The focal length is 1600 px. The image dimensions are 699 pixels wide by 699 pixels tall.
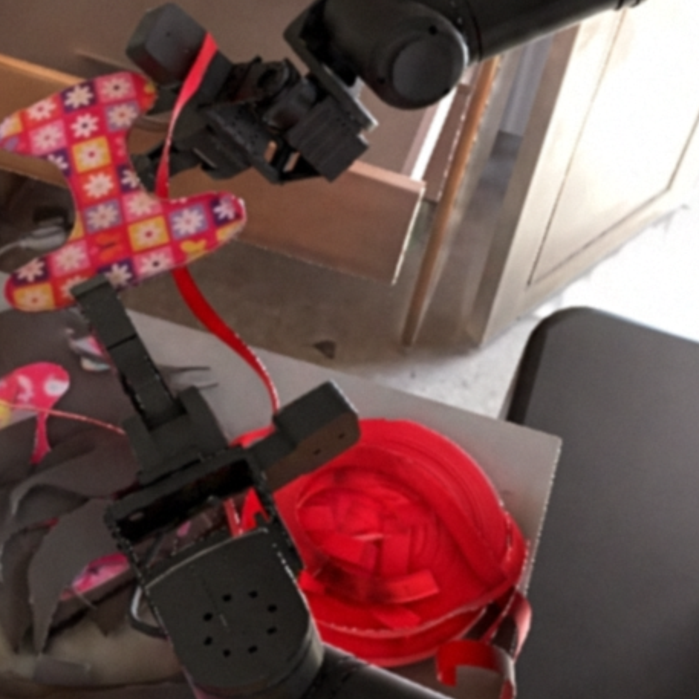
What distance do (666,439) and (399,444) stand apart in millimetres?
529

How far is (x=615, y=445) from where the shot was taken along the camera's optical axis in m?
1.655

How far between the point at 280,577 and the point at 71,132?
0.450 metres

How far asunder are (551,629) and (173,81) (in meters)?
0.666

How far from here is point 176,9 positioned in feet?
3.935

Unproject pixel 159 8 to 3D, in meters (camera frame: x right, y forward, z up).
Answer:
(-0.141, 1.197, 0.254)

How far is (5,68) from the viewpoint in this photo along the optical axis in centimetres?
142.4

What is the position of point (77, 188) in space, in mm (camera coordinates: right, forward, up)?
(-200, 1178, 118)

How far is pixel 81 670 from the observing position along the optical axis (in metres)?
1.105

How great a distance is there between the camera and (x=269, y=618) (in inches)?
34.58

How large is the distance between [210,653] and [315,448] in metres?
0.196

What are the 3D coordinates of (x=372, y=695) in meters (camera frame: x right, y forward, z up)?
(0.013, 0.878, -0.189)

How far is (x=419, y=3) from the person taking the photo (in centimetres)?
118.1

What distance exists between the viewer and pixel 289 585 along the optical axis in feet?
2.939

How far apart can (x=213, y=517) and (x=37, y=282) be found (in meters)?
0.217

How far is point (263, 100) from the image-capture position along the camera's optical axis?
1.190m

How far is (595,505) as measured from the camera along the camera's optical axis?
1617mm
